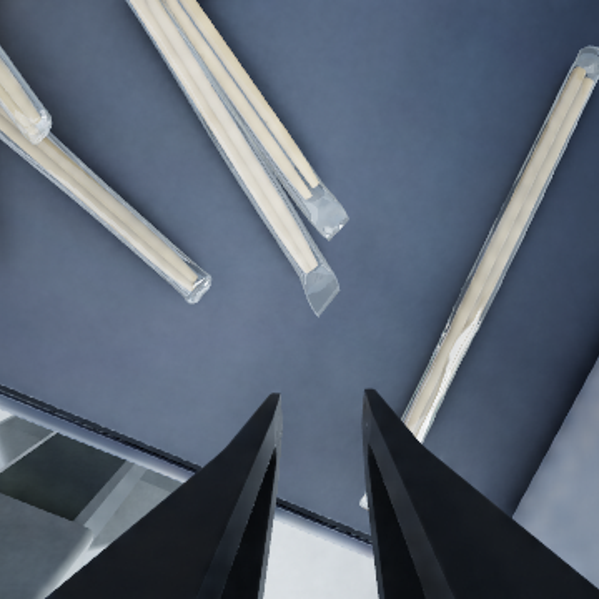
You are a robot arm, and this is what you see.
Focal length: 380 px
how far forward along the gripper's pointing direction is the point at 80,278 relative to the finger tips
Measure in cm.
7.5 centimetres forward.

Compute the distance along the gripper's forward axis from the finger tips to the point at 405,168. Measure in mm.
It's 100 millimetres.

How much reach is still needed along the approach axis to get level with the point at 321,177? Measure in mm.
Estimated 97 millimetres.

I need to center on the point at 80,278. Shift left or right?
Should be left.

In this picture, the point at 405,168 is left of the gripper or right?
For the point at 405,168, it's right.

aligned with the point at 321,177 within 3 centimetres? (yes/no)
No.

